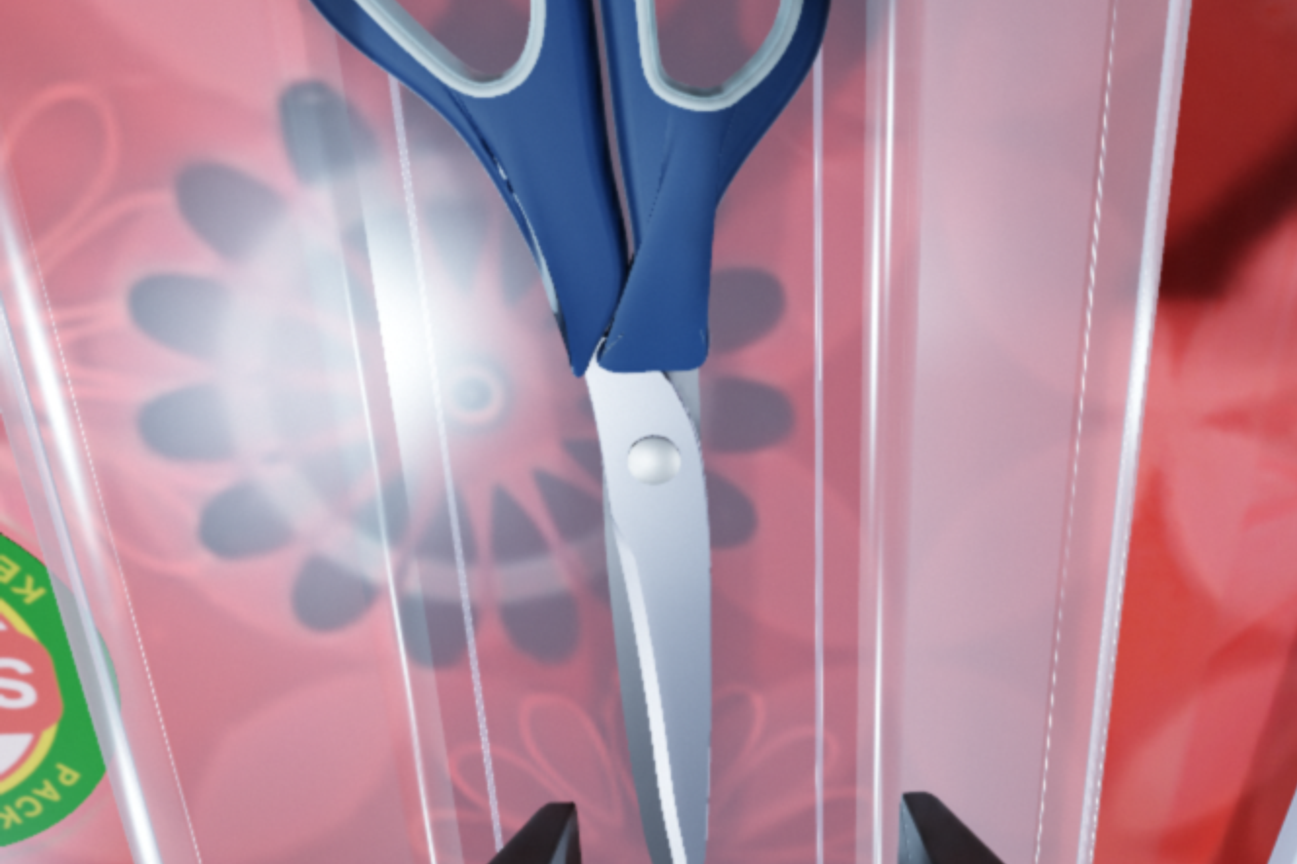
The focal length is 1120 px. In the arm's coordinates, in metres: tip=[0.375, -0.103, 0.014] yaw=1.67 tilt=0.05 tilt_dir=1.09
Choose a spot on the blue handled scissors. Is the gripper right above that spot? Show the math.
Blue handled scissors: pixel (580, 221)
Spot straight below the gripper: (709, 464)
Gap right in the picture ≈ -0.018 m
Gap up in the picture ≈ 0.044 m
Picture right, in the arm's axes = (cos(yaw), sin(yaw)) = (cos(1.67), sin(1.67)) = (-0.099, 0.995)
Picture up, in the arm's axes = (-sin(yaw), cos(yaw)) = (-0.995, -0.099)
Move = gap right × picture right + gap up × picture up = -0.018 × (-0.099, 0.995) + 0.044 × (-0.995, -0.099) = (-0.042, -0.022) m
Target = tip + move = (0.375, -0.103) + (-0.042, -0.022) = (0.333, -0.125) m
Length of the move = √((-0.042)² + (-0.022)²) = 0.047 m
Lined up (within 0.02 m)? 0.047 ≥ 0.02, so no
